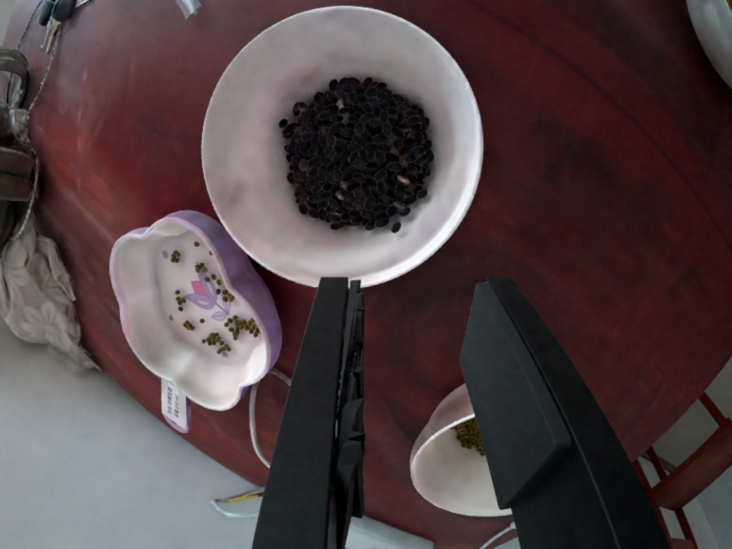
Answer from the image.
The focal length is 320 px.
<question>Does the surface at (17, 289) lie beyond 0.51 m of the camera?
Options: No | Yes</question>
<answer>No</answer>
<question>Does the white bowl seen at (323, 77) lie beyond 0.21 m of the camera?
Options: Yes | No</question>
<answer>No</answer>
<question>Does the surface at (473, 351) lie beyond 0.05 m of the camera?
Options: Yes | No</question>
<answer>Yes</answer>
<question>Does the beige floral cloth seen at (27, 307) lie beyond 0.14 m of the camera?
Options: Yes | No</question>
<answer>Yes</answer>
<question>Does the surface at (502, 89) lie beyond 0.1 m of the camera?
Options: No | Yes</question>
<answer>Yes</answer>
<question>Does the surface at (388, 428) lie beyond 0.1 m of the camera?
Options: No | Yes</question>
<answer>Yes</answer>
